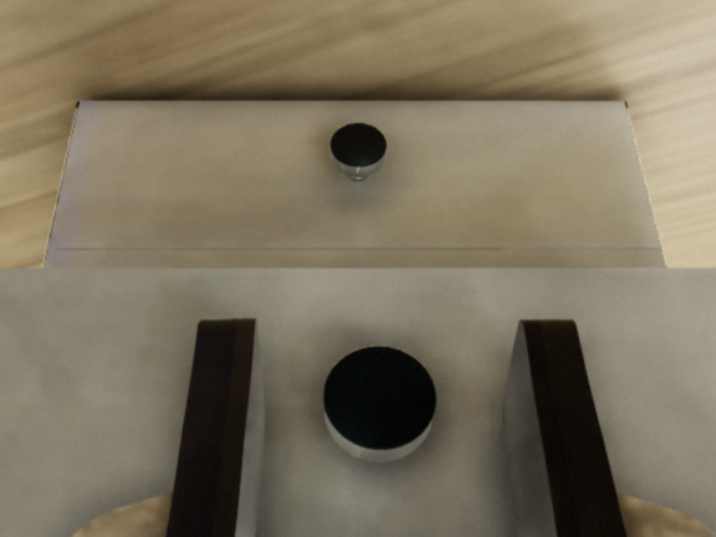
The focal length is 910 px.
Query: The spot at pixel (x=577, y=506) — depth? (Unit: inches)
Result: about 3.8in
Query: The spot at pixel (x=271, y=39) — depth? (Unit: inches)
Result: about 9.7in
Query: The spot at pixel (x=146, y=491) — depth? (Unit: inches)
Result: about 4.9in
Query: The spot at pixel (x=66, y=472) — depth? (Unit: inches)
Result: about 4.9in
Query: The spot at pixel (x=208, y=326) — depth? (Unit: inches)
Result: about 4.5in
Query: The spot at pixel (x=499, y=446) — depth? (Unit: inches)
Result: about 5.1in
